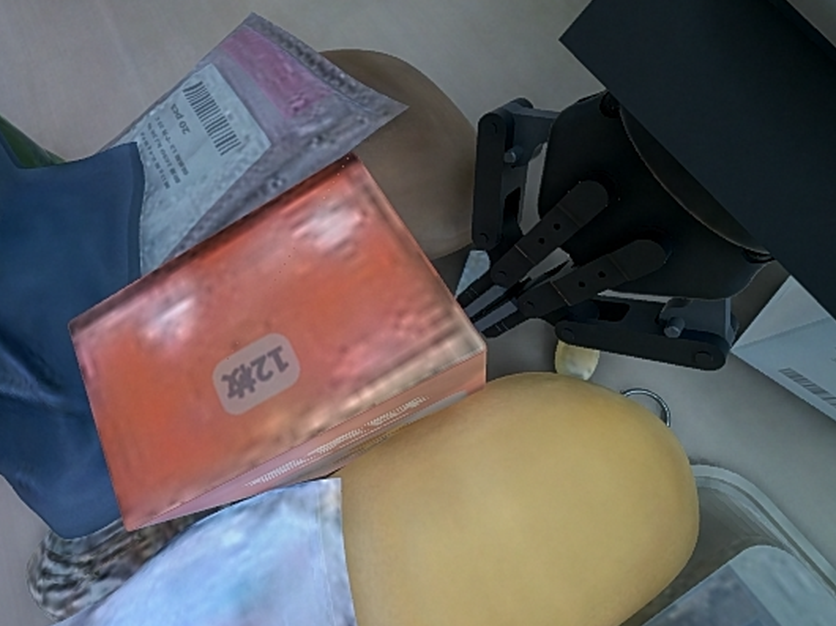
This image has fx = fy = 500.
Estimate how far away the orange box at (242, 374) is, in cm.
12.7
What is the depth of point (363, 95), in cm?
23.5
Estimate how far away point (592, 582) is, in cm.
16.5
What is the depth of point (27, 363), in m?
0.226
